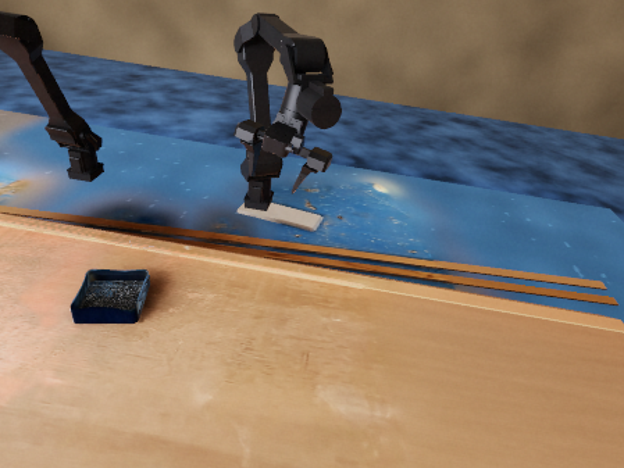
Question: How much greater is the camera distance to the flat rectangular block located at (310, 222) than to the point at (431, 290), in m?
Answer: 0.696 metres

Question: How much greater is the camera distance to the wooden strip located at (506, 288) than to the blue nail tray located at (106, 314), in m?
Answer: 0.671 metres

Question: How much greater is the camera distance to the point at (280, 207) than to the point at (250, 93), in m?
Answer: 0.699 metres

